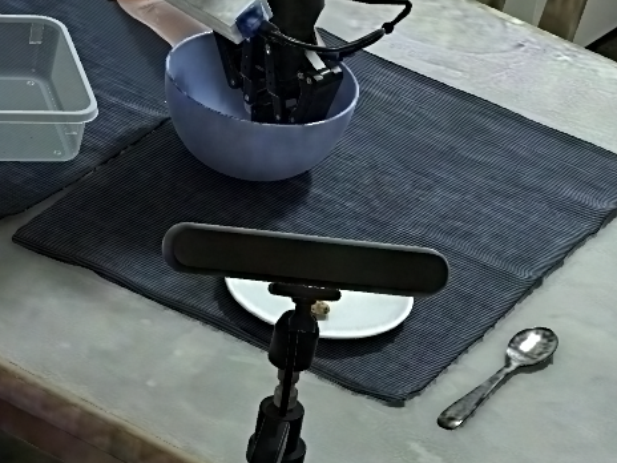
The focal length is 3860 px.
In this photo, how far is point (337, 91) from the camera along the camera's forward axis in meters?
2.918

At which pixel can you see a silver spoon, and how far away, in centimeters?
(535, 343), 282.7 centimeters

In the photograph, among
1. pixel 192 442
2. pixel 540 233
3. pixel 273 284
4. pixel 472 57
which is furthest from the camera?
pixel 472 57

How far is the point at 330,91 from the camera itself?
2910 millimetres

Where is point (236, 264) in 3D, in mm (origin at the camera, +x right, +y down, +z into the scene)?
(-43, 19, 2292)

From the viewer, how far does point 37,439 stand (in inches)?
108.25

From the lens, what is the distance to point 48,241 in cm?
284.2

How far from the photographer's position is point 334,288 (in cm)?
231.9

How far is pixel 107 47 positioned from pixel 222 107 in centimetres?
14.0

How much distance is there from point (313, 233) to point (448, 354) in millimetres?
176

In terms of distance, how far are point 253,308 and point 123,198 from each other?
0.180 m

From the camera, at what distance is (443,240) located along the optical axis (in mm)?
2935

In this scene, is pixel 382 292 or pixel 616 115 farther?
pixel 616 115

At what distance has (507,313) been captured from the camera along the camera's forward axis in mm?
2866

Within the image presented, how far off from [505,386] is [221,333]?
0.684ft

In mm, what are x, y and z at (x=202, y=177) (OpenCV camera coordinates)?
(-81, -41, 2959)

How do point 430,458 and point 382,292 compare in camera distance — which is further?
point 430,458

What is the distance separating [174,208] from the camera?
291.4 centimetres

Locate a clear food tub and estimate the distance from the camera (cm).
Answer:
[44, 87], 303.6 cm
